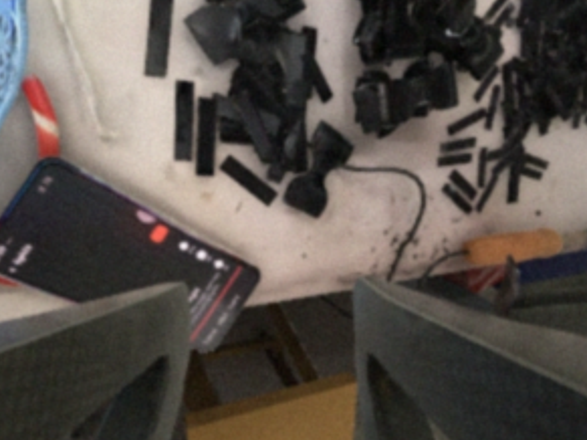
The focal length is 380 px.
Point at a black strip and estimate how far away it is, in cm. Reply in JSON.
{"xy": [259, 138], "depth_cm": 25.4}
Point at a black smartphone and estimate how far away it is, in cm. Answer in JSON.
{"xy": [101, 239], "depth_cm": 22.6}
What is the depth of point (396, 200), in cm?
32.5
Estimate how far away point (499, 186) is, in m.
0.37
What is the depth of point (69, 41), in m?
0.21
